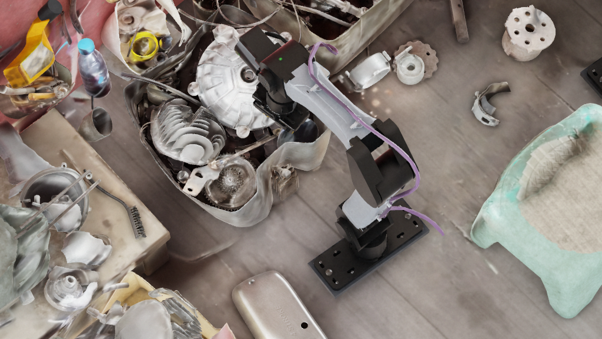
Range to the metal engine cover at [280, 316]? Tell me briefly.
The distance from the camera to the metal engine cover at [280, 316] is 4.0 m.
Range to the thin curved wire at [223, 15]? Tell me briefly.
The distance from the camera to the thin curved wire at [223, 15] is 4.1 m.
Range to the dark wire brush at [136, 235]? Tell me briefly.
The distance from the camera to the dark wire brush at [136, 235] is 4.0 m.
